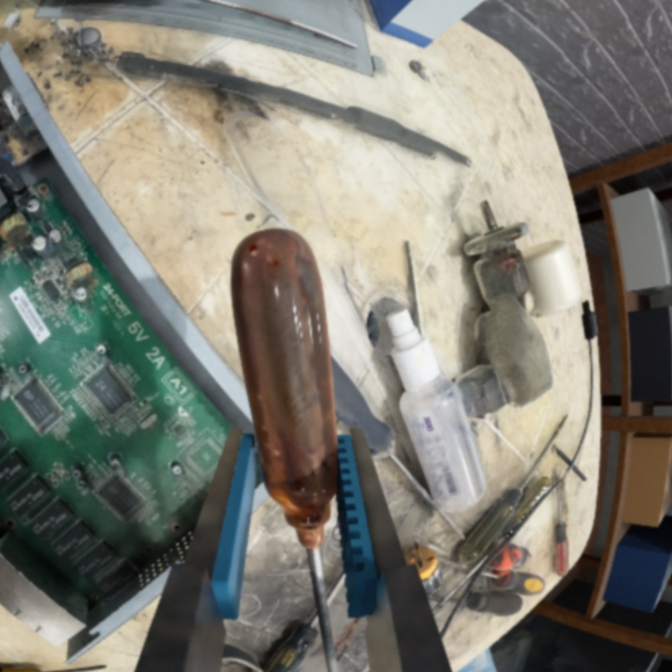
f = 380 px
Say whether the green circuit board @ (31, 443) is located less than 60 mm from the camera that shot this. -> no
what's the real distance the reddish-brown handled screwdriver @ (298, 461) to the surface at (207, 236)
Report lengths in millimetres. -> 161
Need depth of the surface at (259, 68) from the camera. Report lengths in millimetres. -> 226
In terms of distance to the camera, which is greater: the reddish-brown handled screwdriver @ (298, 461) or the clear spray bottle @ (455, 454)? -> clear spray bottle
Is the blue white bulb carton @ (413, 11) in excess of 120 mm from the lens? -> yes
